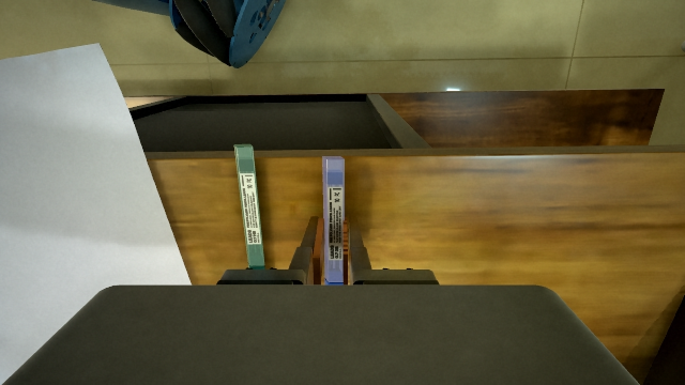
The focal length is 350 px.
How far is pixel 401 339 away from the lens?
0.080 metres

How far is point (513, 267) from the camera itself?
205mm

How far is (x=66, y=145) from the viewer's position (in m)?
0.177

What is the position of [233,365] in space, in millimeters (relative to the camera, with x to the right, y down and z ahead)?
(-23, 36, 74)

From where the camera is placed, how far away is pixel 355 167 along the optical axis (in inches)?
7.22

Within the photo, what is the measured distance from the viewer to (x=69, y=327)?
0.084 m

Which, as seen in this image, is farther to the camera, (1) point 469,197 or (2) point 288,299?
(1) point 469,197

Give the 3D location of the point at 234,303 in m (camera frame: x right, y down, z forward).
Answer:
(-0.028, 0.029, 0.092)

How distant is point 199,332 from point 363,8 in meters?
0.575

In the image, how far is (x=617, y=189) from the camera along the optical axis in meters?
0.188

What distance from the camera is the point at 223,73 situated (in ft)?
1.931

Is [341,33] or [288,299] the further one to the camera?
[341,33]

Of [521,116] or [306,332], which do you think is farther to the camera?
[521,116]

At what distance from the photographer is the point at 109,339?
8.0cm

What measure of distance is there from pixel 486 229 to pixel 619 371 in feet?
0.417

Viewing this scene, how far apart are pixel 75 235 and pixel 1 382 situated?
0.135m

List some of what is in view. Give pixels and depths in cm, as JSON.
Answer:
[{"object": "green lead refill tube", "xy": [255, 251], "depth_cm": 19.5}]

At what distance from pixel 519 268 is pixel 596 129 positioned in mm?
435
